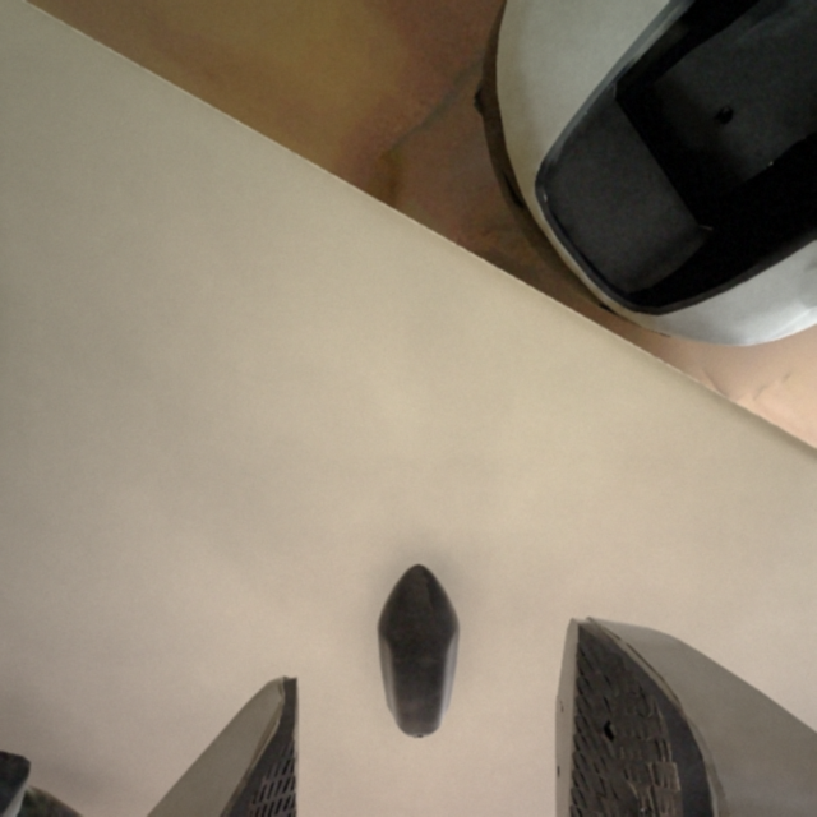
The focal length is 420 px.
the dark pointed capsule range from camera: 9.3 centimeters.
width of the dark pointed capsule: 1.9 centimeters.
